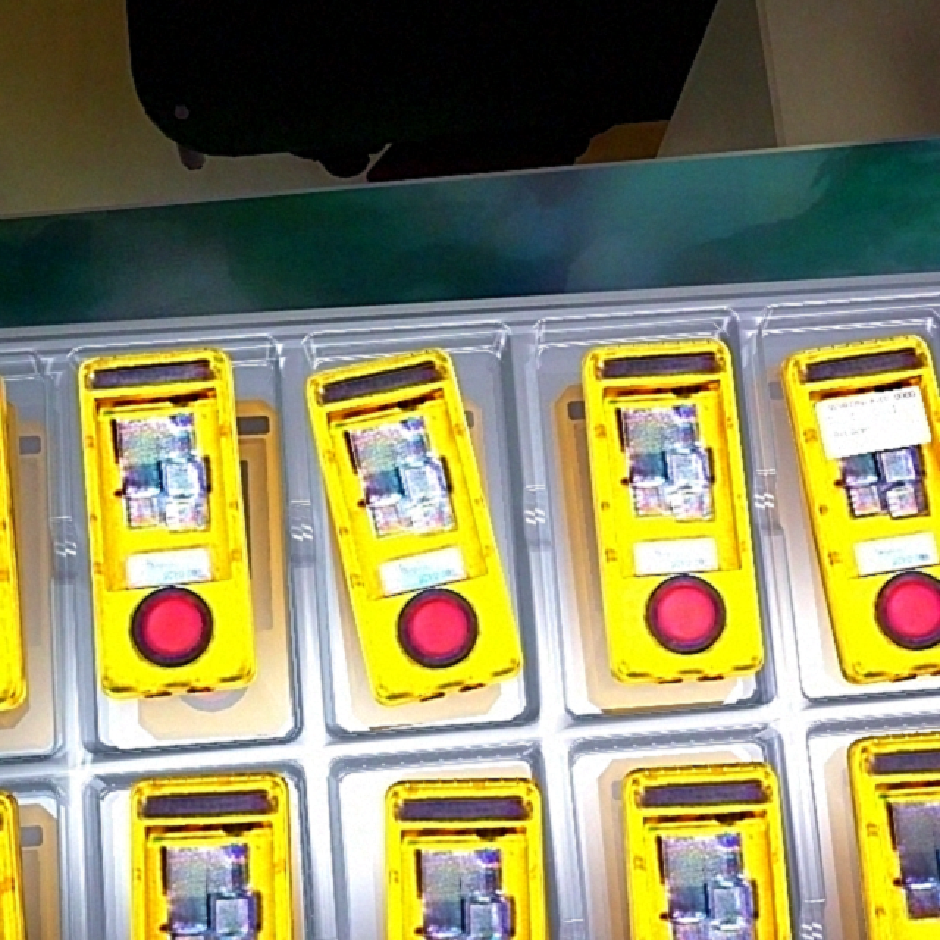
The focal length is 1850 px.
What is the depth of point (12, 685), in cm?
72.2
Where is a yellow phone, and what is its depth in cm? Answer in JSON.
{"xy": [664, 420], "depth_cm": 76.4}
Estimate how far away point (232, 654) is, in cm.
72.9
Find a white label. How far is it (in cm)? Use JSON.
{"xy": [859, 417], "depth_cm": 76.7}
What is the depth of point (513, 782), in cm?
72.7
